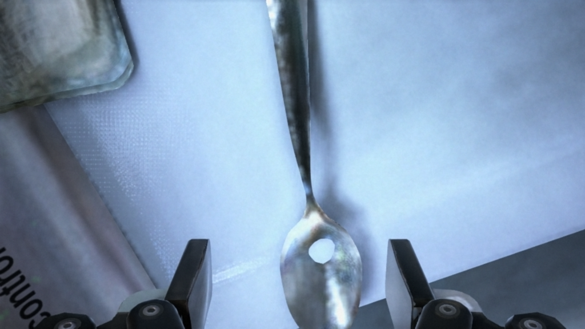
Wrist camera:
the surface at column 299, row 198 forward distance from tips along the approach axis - 53 mm
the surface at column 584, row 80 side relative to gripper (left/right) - right
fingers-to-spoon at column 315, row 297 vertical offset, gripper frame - down: 44 mm
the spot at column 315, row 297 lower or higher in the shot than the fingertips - lower
